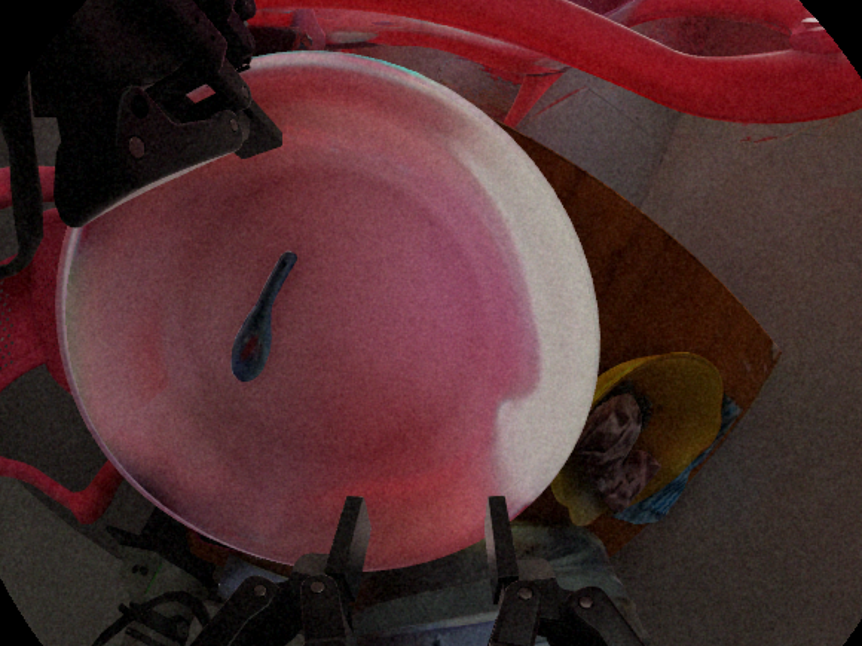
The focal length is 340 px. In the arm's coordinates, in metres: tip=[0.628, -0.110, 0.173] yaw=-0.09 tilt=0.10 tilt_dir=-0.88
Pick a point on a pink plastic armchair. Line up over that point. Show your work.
Pink plastic armchair: pixel (465, 6)
Spot straight below the gripper: (420, 351)
Gap right in the image ≈ 0.023 m
Gap up in the image ≈ 0.221 m
Image right, in the arm's axes = (cos(yaw), sin(yaw)) = (cos(-0.09), sin(-0.09)) = (0.996, -0.090)
Image up, in the arm's axes = (-sin(yaw), cos(yaw)) = (0.090, 0.996)
Move = gap right · image right + gap up · image up = 0.023 · (0.996, -0.090) + 0.221 · (0.090, 0.996) = (0.043, 0.218) m
New position = tip + move = (0.628, -0.110) + (0.043, 0.218) = (0.671, 0.108) m
Distance to move = √(0.043² + 0.218²) = 0.222 m
Lined up before the move (within 0.02 m)? 0.222 ≥ 0.02, so no
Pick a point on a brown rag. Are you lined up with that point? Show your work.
Brown rag: pixel (596, 440)
Spot straight below the gripper: (420, 351)
Gap right in the image ≈ 0.136 m
Gap up in the image ≈ -0.057 m
Image right, in the arm's axes = (cos(yaw), sin(yaw)) = (cos(-0.09), sin(-0.09)) = (0.996, -0.090)
Image up, in the arm's axes = (-sin(yaw), cos(yaw)) = (0.090, 0.996)
Move = gap right · image right + gap up · image up = 0.136 · (0.996, -0.090) + (-0.057) · (0.090, 0.996) = (0.130, -0.069) m
New position = tip + move = (0.628, -0.110) + (0.130, -0.069) = (0.758, -0.179) m
Distance to move = √(0.130² + (-0.069)²) = 0.147 m
Lined up (within 0.02 m)? 0.147 ≥ 0.02, so no
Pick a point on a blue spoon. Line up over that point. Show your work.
Blue spoon: pixel (248, 339)
Spot straight below the gripper: (420, 351)
Gap right in the image ≈ -0.133 m
Gap up in the image ≈ 0.019 m
Image right, in the arm's axes = (cos(yaw), sin(yaw)) = (cos(-0.09), sin(-0.09)) = (0.996, -0.090)
Image up, in the arm's axes = (-sin(yaw), cos(yaw)) = (0.090, 0.996)
Move = gap right · image right + gap up · image up = -0.133 · (0.996, -0.090) + 0.019 · (0.090, 0.996) = (-0.131, 0.031) m
New position = tip + move = (0.628, -0.110) + (-0.131, 0.031) = (0.497, -0.079) m
Distance to move = √((-0.131)² + 0.031²) = 0.135 m
Lined up before the move (within 0.02 m)? 0.135 ≥ 0.02, so no
